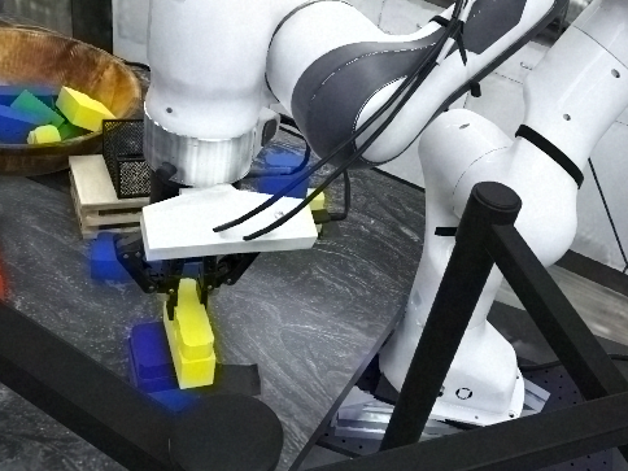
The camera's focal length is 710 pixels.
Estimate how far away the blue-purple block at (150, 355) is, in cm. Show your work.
Physical size ≈ 7.3 cm
Edges: (144, 323), (158, 391)
Size in the image = √((158 − 144)² + (391 − 323)²) = 69 px
Distance from the camera = focal length × physical size ÷ size in the image = 710 × 7.3 ÷ 69 = 75.1 cm
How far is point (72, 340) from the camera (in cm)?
79.5
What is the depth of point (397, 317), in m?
0.98
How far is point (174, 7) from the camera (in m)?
0.48
